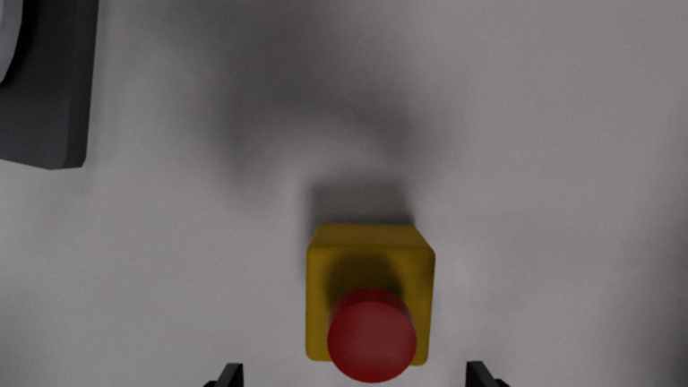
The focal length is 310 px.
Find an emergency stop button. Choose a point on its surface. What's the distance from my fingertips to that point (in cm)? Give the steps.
Where the fingertips would meet: pixel (354, 365), depth ≈ 13.3 cm
Emergency stop button: pixel (355, 280), depth ≈ 16.2 cm
Forward = object depth − fingertip depth = 16.2 − 13.3 = 2.9 cm
Right of the fingertips ≈ 0.2 cm
Down from the fingertips ≈ -2.8 cm
Total distance = √(forward² + right² + down²) = √(2.9² + 0.2² + (-2.8)²) = 4.0 cm
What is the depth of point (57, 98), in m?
0.193
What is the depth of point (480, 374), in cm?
11.1
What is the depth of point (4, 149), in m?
0.199
